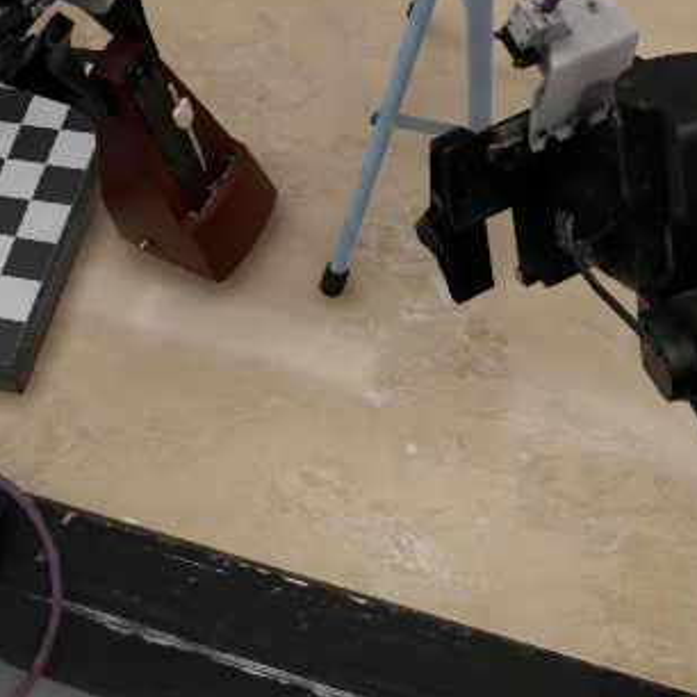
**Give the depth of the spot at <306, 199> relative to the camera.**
about 39.4 in

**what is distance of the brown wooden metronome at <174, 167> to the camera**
about 34.5 in

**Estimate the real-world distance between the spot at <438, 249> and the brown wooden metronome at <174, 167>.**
about 8.8 in

